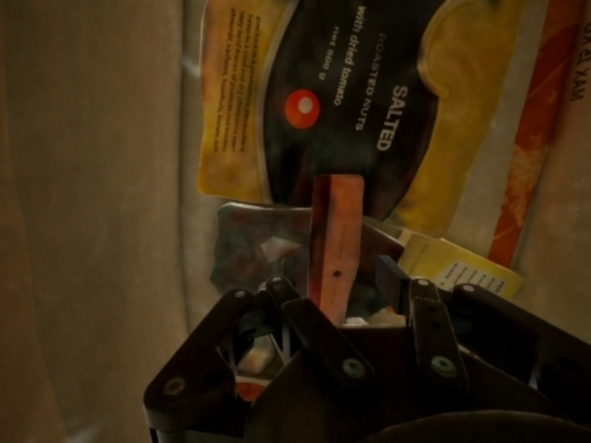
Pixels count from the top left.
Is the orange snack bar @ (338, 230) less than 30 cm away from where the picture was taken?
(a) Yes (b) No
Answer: (a) Yes
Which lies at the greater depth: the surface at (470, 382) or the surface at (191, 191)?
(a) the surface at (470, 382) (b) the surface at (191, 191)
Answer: (b) the surface at (191, 191)
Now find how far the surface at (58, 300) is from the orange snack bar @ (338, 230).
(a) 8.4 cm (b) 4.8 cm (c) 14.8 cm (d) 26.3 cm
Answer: (c) 14.8 cm
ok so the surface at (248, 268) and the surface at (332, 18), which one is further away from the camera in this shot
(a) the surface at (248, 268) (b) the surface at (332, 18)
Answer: (a) the surface at (248, 268)
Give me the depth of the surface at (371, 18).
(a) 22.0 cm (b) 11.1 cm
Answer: (b) 11.1 cm
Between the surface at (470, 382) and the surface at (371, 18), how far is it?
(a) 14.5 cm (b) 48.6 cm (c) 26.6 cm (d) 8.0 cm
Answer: (a) 14.5 cm
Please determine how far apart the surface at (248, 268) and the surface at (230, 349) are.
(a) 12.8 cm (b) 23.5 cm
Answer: (a) 12.8 cm
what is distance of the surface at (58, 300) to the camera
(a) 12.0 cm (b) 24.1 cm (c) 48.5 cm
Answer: (a) 12.0 cm
